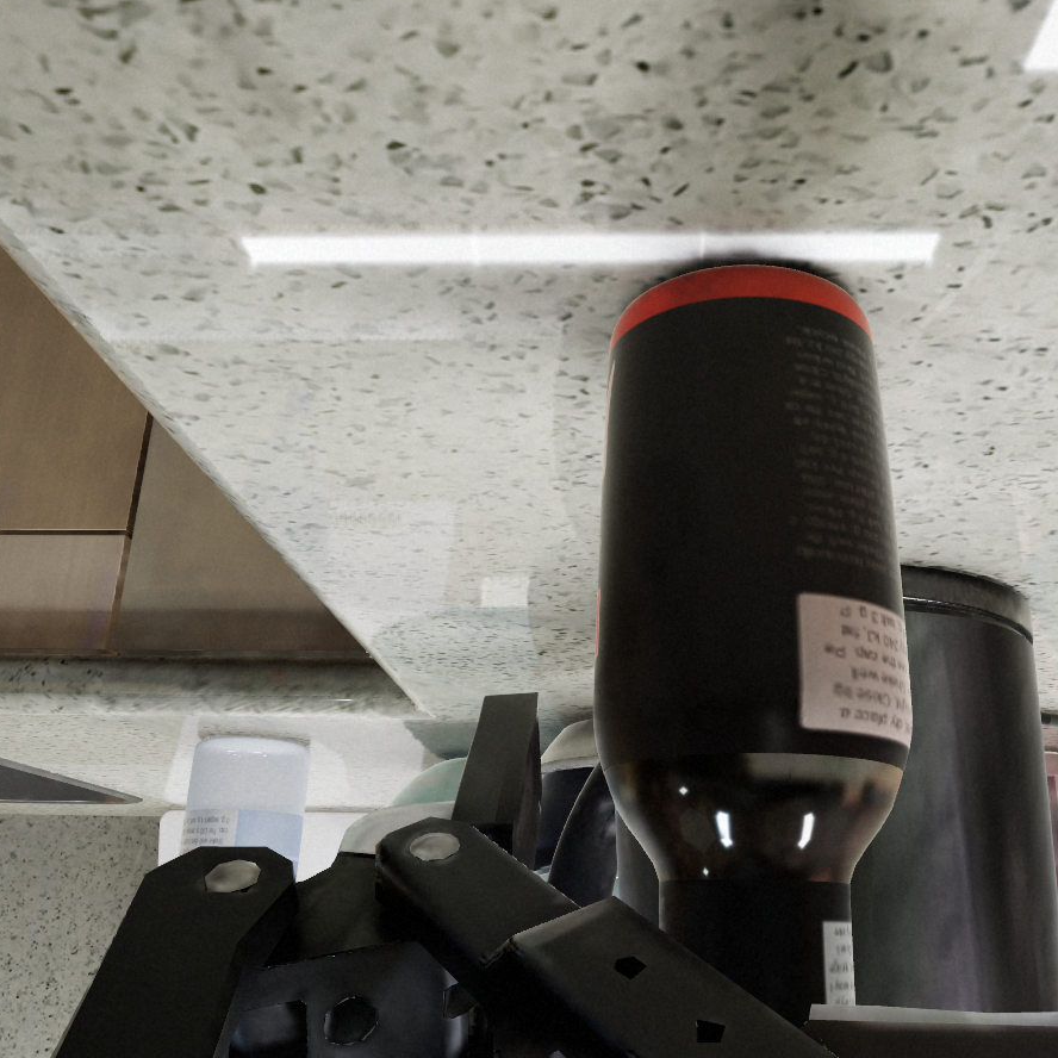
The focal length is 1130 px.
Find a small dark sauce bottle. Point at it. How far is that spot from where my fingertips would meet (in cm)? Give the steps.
Where the fingertips would meet: pixel (832, 725), depth: about 16.9 cm
Small dark sauce bottle: pixel (769, 841), depth: about 16.4 cm
Forward = object depth - fingertip depth = 16.4 - 16.9 = -0.5 cm
Right of the fingertips: about -1.0 cm
Down from the fingertips: about 1.6 cm
Straight-line distance = sqrt(forward^2 + right^2 + down^2) = sqrt((-0.5)^2 + (-1.0)^2 + 1.6^2) = 2.0 cm
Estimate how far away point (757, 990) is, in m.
0.160
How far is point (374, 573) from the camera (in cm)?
37.2
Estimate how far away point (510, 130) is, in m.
0.166
